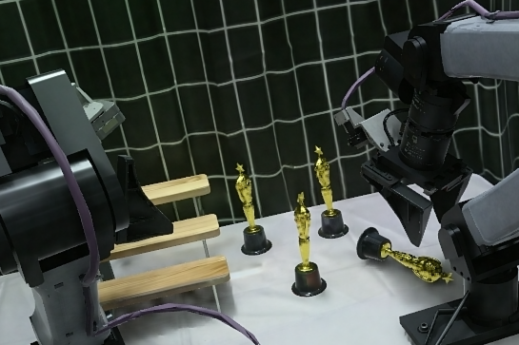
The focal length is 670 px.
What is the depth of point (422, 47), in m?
0.706
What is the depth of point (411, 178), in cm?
81.6
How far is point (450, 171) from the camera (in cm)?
83.0
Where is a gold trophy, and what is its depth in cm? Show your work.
Position in the image: (381, 245)
Endpoints: (359, 238), (438, 279)
Size in the image = sqrt((438 - 359)^2 + (279 - 238)^2) = 89 px
True size ≈ 12.8 cm
Depth = focal length * true size / size in the image = 670 * 12.8 / 89 = 96.4 cm
